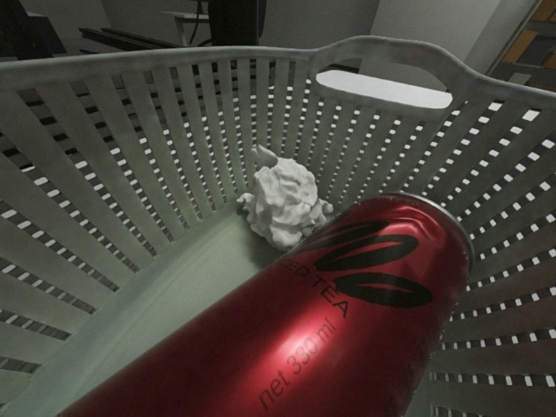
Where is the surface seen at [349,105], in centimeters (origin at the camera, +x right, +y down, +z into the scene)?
(4.1, -5.9, 11.0)

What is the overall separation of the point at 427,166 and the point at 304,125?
0.075 m

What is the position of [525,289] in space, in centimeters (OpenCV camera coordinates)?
(8.1, 2.6, 6.3)

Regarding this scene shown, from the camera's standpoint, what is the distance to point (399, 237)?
0.064 m

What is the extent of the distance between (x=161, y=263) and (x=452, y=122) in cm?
16.6

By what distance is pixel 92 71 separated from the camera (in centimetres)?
6.1

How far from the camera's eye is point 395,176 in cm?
11.6

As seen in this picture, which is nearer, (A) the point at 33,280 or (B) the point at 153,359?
(B) the point at 153,359

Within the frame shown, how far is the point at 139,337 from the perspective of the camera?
8.7 centimetres

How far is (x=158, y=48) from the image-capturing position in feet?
1.702

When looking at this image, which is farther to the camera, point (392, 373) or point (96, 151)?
point (96, 151)

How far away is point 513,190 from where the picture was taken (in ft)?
0.256

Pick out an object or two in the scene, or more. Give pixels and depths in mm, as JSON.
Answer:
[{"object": "white waste paper", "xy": [280, 189], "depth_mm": 86}, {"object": "green basket", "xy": [222, 263], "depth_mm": 114}]

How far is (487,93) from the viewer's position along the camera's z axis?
0.267 feet

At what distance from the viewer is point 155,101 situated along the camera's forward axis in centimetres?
8.0

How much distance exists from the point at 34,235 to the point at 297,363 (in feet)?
0.592

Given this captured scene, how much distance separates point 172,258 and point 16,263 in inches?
2.26

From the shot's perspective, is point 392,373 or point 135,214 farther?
point 135,214
